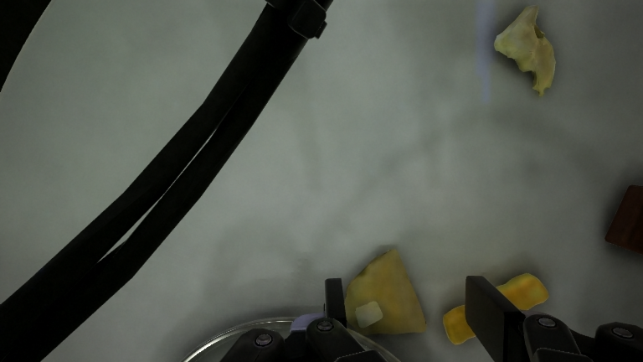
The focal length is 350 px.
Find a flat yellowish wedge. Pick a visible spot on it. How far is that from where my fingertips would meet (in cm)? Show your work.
Where the fingertips would meet: at (401, 293), depth ≈ 15.9 cm
Flat yellowish wedge: at (374, 292), depth ≈ 18.7 cm
Ahead = object depth - fingertip depth = 18.7 - 15.9 = 2.8 cm
Right of the fingertips ≈ -0.8 cm
Down from the fingertips ≈ 0.9 cm
Straight-line distance = √(ahead² + right² + down²) = √(2.8² + (-0.8)² + 0.9²) = 3.0 cm
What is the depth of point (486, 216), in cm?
18.8
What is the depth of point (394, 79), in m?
0.180
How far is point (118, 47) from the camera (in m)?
0.178
